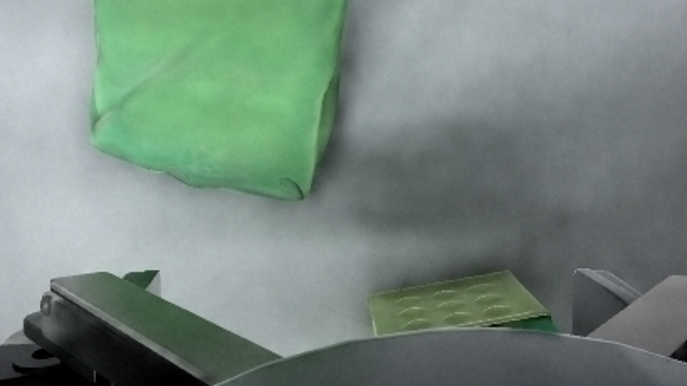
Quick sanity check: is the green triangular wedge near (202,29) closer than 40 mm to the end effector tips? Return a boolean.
False
